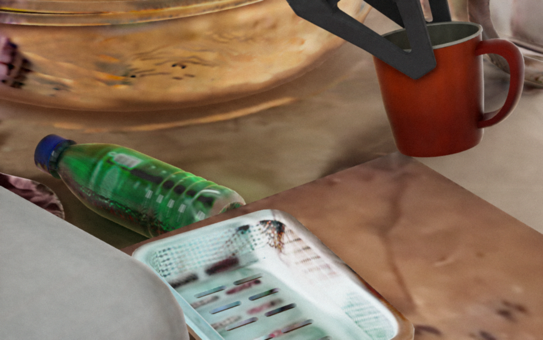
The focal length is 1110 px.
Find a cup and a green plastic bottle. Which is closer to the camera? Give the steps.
Cup: at (457, 81), depth ≈ 60.7 cm
Green plastic bottle: at (86, 170), depth ≈ 78.7 cm
Depths: 60.7 < 78.7
Closer: cup
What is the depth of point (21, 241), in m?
0.394
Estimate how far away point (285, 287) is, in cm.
60.3
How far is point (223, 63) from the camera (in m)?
0.904
